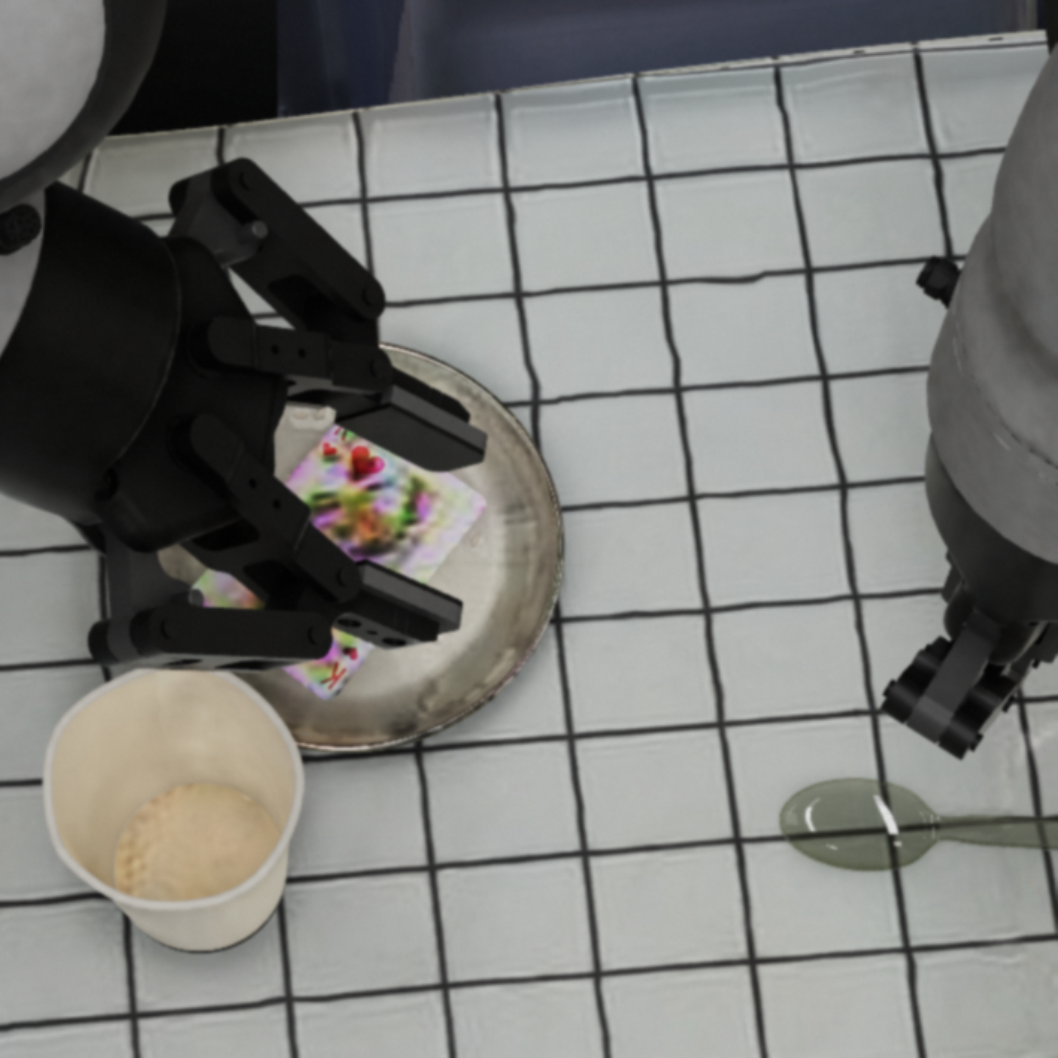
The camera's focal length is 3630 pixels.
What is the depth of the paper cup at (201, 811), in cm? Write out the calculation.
Physical size ≈ 7.3 cm
Edges: (43, 806), (298, 815)
Size in the image = √((298 - 43)² + (815 - 806)²) = 255 px
Distance from the camera = focal length × physical size / size in the image = 3630 × 7.3 / 255 = 103.9 cm
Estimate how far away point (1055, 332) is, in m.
0.759
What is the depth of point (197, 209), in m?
0.921
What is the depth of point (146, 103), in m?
1.357
